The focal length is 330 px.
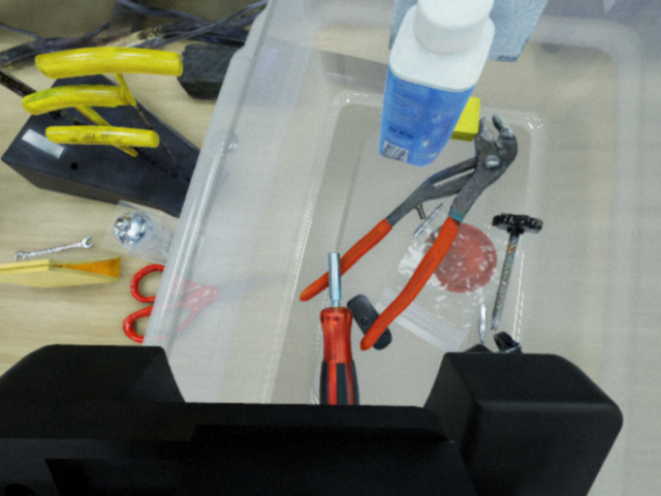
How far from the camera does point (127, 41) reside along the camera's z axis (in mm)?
368

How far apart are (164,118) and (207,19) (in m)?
0.133

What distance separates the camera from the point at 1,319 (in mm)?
322

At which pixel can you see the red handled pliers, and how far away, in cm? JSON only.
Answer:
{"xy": [506, 145], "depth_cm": 29.6}

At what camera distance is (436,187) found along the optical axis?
0.298 meters

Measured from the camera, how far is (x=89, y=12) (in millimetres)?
398

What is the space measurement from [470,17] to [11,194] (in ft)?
1.524

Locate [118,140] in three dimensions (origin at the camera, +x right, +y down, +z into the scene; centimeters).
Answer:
(-14.6, -7.4, 22.1)

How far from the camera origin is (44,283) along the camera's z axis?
30.6 centimetres

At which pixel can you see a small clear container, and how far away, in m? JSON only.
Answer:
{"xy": [131, 229], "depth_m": 0.241}

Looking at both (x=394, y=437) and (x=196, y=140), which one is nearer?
(x=394, y=437)

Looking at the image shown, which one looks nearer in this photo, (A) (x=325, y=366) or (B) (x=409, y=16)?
(B) (x=409, y=16)

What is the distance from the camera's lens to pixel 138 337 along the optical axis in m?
0.300

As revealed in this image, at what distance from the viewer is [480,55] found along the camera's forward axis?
20.1cm

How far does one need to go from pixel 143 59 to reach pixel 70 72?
0.044m

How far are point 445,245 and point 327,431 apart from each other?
263 mm

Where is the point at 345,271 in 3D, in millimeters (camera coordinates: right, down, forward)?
(13, 21, 293)

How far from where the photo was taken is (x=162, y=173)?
31.8cm

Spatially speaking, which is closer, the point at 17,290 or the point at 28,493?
the point at 28,493

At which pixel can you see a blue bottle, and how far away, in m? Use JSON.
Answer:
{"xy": [448, 80], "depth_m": 0.201}
